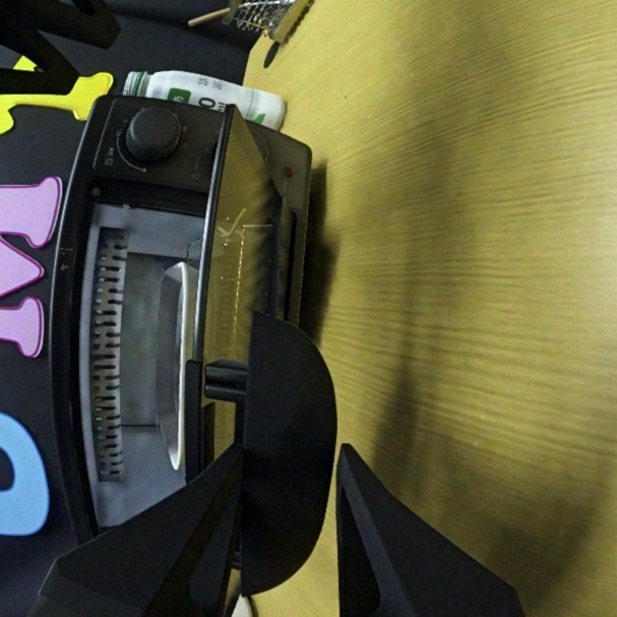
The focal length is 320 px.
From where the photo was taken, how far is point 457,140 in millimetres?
147

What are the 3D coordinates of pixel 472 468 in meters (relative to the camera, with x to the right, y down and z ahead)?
(0.080, 0.076, 0.127)

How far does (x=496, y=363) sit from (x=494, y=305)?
26 millimetres

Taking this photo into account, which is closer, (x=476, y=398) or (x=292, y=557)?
(x=292, y=557)

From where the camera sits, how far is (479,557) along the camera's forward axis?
109mm

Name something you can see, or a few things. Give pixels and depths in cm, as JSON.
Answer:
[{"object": "wire basket", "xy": [283, 13], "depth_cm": 36.7}]

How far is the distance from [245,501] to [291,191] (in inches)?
8.30

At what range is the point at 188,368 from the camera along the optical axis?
0.09 m

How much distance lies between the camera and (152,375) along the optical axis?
402mm

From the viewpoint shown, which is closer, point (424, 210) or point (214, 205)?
point (214, 205)

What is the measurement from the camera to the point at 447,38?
14.3 cm

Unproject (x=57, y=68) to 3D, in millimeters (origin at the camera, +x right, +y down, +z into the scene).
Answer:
(-107, -107, 79)

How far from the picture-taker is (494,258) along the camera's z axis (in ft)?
0.43

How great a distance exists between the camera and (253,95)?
319mm

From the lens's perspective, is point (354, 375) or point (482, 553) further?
point (354, 375)

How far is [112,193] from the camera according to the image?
0.562 ft

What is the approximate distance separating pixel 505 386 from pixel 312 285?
17.5 cm

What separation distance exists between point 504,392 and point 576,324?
0.04 m
